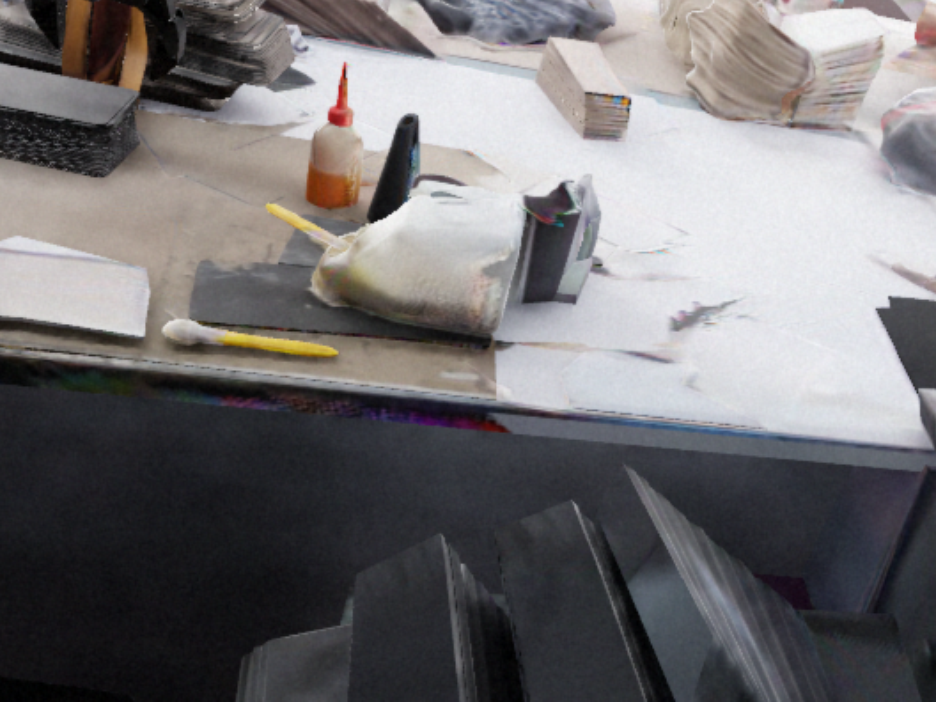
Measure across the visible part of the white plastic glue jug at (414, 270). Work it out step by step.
True size ~ 12.4 cm
Opposite edges: (406, 318), (427, 197)
Apparent size = sqrt((427 - 406)**2 + (318 - 197)**2) = 123 px
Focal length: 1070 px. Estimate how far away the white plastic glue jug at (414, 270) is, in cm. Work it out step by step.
Distance = focal length * true size / apparent size = 1070 * 12.4 / 123 = 107.9 cm
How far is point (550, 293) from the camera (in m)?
1.178
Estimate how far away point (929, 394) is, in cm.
112.6
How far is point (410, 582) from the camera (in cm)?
79.2
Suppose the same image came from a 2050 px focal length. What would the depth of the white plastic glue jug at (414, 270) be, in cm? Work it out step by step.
Distance = focal length * true size / apparent size = 2050 * 12.4 / 123 = 206.7 cm
